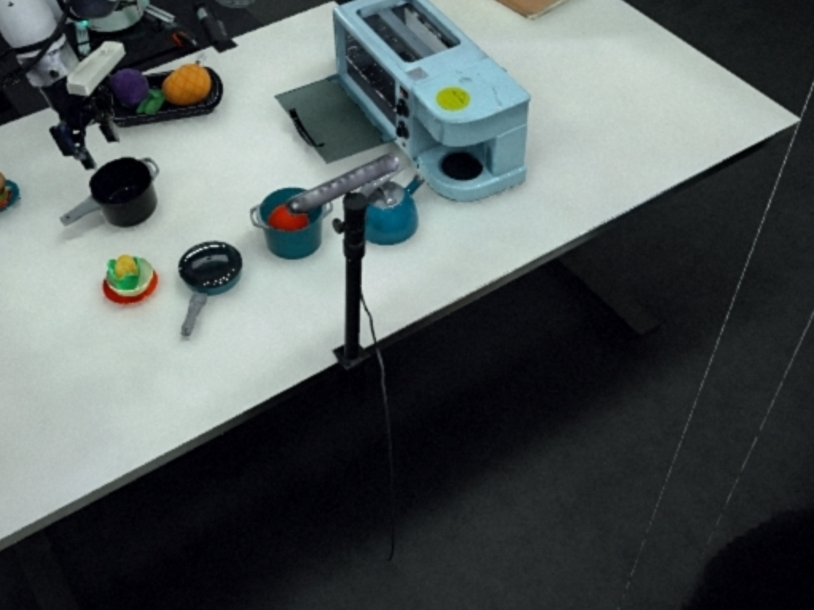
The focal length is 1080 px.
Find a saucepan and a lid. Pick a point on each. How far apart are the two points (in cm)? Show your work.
Saucepan: at (128, 193), depth ≈ 208.3 cm
Lid: at (199, 268), depth ≈ 190.3 cm
Difference in the image plane ≈ 20.8 cm
Depth difference = 208.3 - 190.3 = 18.0 cm
Straight-line distance = √(difference in the image plane² + depth difference²) = √(20.8² + 18.0²) = 27.5 cm
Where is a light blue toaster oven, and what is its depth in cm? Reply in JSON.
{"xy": [472, 128], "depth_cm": 193.6}
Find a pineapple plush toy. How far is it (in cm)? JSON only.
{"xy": [182, 85], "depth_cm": 223.8}
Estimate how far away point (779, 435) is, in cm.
254.8
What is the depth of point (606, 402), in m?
2.630
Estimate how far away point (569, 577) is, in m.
2.306
